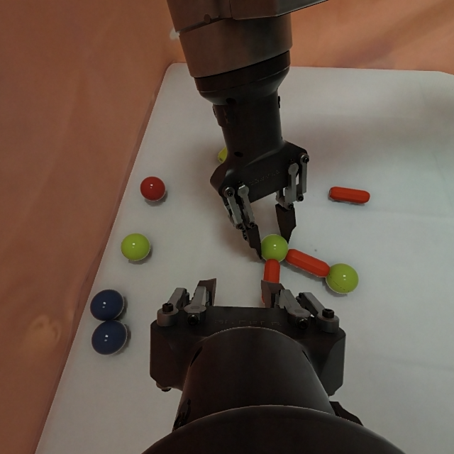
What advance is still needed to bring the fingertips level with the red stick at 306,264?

To be level with the red stick at 306,264, the gripper must still advance 45 millimetres.

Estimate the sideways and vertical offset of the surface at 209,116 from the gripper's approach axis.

In gripper coordinates, pointing the fingers straight at the surface at 209,116 calls for a shift of 45 millimetres to the left and 236 millimetres up.

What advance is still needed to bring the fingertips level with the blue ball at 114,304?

To be level with the blue ball at 114,304, the gripper must still advance 26 millimetres.

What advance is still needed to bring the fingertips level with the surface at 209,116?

To be level with the surface at 209,116, the gripper must still advance 199 millimetres.

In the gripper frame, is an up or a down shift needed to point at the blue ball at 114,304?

In the tool frame, the vertical direction toward the blue ball at 114,304 is down.

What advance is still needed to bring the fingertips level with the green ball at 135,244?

To be level with the green ball at 135,244, the gripper must still advance 53 millimetres.

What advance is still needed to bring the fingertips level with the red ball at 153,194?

To be level with the red ball at 153,194, the gripper must still advance 95 millimetres.

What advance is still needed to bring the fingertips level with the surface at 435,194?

To be level with the surface at 435,194, the gripper must still advance 115 millimetres.

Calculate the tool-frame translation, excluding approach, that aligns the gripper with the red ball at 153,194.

To line the gripper up with the red ball at 153,194 in its own frame, it should move 112 millimetres to the left and 93 millimetres up.

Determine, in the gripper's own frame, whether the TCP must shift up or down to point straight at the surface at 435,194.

In the tool frame, the vertical direction toward the surface at 435,194 is up.

